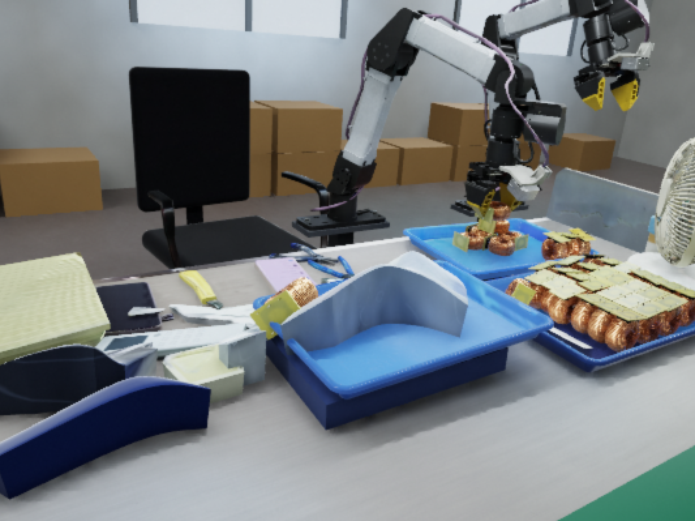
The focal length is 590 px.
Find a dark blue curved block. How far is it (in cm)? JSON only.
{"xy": [114, 417], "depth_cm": 56.7}
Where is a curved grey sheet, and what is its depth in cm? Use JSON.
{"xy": [377, 298], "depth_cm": 76.9}
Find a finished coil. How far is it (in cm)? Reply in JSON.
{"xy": [501, 214], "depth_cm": 111.4}
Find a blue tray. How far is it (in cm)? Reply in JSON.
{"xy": [414, 354], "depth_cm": 72.4}
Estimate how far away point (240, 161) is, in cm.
213.5
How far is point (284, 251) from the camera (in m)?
1.87
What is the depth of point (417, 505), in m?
0.55
